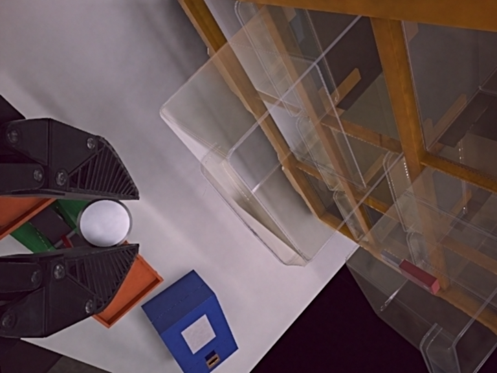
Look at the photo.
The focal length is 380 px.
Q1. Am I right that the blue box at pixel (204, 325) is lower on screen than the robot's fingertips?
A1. yes

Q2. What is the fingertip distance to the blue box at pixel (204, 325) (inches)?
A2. 12.1

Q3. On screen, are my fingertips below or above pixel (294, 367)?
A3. above

